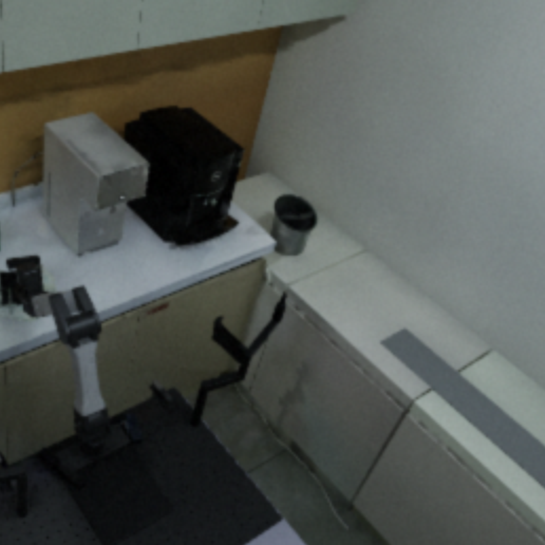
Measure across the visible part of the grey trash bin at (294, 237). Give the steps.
Real size: about 23.1 cm
Edges: (289, 255), (298, 196)
Size in the image = sqrt((298 - 289)^2 + (255 - 196)^2) = 60 px
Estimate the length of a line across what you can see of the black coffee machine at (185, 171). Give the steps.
Real size: about 48.9 cm
Edges: (183, 107), (188, 244)
Size in the image = sqrt((188 - 183)^2 + (244 - 107)^2) = 137 px
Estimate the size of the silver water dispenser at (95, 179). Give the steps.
Real size: about 43.6 cm
Edges: (93, 250), (98, 116)
Size in the image = sqrt((98 - 93)^2 + (250 - 116)^2) = 134 px
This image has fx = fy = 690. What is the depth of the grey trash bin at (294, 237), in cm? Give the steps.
Depth = focal length * real size / size in the image = 690 * 23.1 / 60 = 265.7 cm
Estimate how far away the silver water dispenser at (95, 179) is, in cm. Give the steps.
Depth = focal length * real size / size in the image = 690 * 43.6 / 134 = 224.5 cm
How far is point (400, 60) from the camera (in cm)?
235.7
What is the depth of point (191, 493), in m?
1.771
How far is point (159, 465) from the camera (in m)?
1.818
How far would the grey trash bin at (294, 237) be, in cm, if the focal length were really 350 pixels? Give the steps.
Depth = focal length * real size / size in the image = 350 * 23.1 / 60 = 134.8 cm
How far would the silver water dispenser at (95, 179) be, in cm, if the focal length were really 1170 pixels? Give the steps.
Depth = focal length * real size / size in the image = 1170 * 43.6 / 134 = 380.7 cm
